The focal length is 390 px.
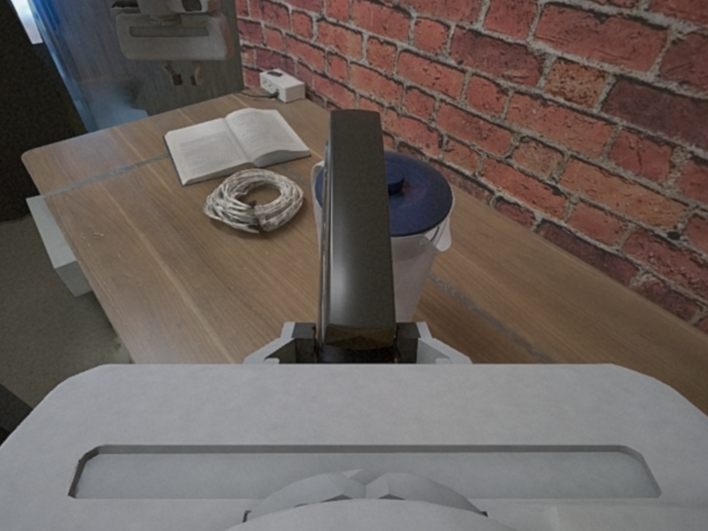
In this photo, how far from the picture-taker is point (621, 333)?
657 mm

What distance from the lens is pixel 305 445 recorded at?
0.105m

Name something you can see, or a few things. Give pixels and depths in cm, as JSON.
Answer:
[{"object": "coiled cable", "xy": [225, 191], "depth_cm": 78.2}, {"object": "white power outlet box", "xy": [275, 79], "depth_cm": 117.2}, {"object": "open book", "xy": [248, 142], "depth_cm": 94.9}, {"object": "black stapler", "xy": [343, 338], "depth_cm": 16.9}]

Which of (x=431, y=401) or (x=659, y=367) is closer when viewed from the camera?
(x=431, y=401)

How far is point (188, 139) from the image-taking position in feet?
3.195

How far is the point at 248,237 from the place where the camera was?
0.767 m

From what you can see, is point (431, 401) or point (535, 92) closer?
point (431, 401)

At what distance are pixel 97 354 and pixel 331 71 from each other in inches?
53.66

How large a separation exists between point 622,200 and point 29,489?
2.644 feet

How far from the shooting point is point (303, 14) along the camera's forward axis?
1.045 metres

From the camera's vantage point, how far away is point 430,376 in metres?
0.131

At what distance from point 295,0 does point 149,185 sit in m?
0.634

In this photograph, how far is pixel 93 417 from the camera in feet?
0.369

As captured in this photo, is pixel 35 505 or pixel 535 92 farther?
pixel 535 92

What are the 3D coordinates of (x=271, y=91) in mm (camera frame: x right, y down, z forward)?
(-253, -531, 1193)

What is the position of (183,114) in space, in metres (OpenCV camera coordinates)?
(-0.479, -0.423, 1.093)

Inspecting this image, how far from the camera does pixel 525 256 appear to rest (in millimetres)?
770

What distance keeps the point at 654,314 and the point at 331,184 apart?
73.4 cm
